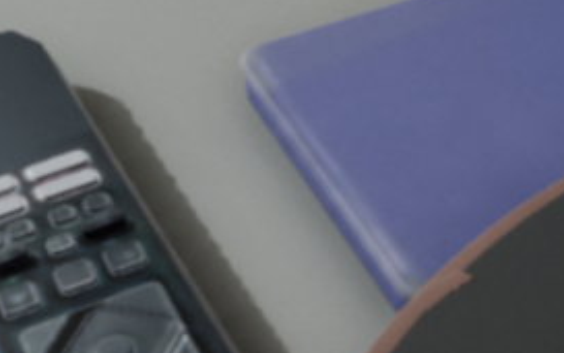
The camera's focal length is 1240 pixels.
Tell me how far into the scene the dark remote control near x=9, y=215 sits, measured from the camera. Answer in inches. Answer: 11.7
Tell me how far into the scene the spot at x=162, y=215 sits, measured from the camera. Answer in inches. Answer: 12.6
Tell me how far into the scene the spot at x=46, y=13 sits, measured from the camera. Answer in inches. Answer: 15.7
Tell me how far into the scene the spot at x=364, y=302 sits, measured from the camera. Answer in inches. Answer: 11.4
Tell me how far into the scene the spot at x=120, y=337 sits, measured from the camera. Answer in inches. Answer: 10.2
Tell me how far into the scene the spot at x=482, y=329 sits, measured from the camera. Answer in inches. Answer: 9.0
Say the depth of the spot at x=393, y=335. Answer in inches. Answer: 9.0
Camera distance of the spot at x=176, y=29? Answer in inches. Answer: 15.2
